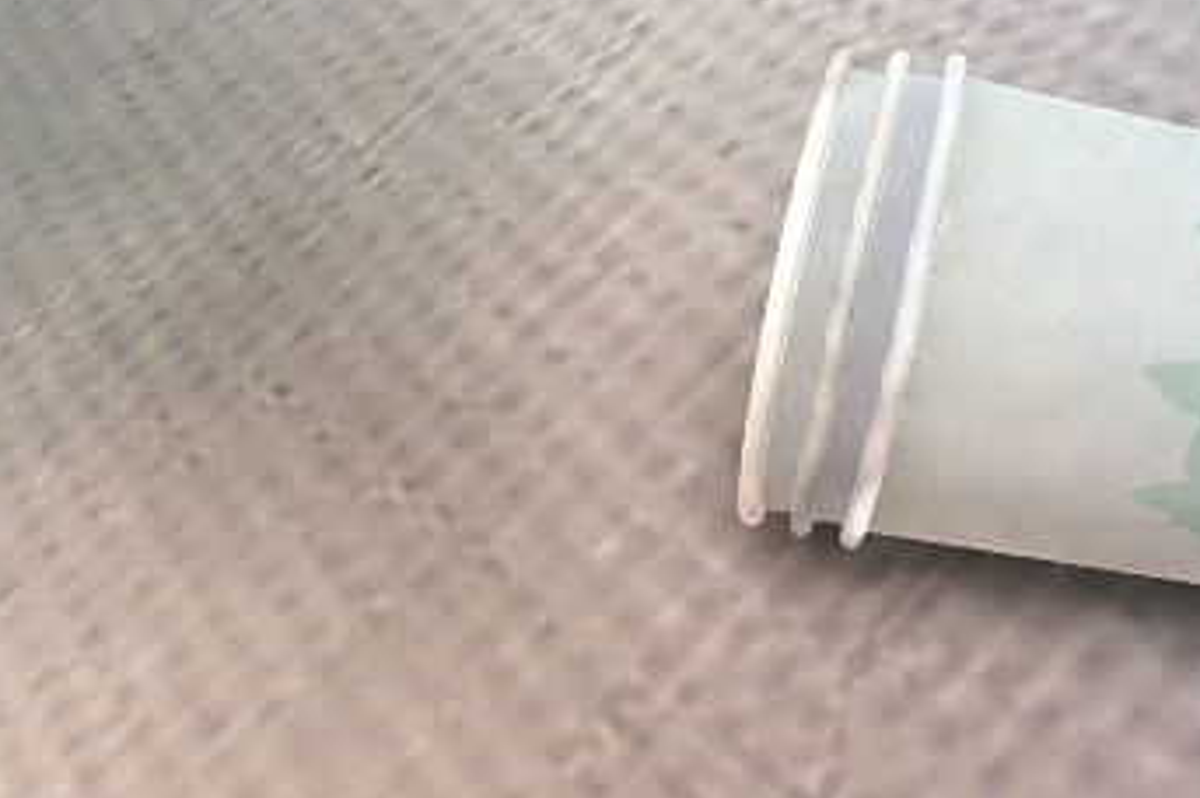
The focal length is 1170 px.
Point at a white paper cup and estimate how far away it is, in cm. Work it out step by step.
Location: (1023, 365)
Endpoints: (1098, 566), (1152, 119)
Span in pixels = sqrt((1152 - 1098)**2 + (566 - 119)**2) = 450 px
Physical span ~ 5.7 cm
Distance from the camera = focal length * physical span / span in pixels = 1170 * 5.7 / 450 = 14.8 cm
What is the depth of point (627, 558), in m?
0.201
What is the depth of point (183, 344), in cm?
25.7
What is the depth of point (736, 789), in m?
0.176
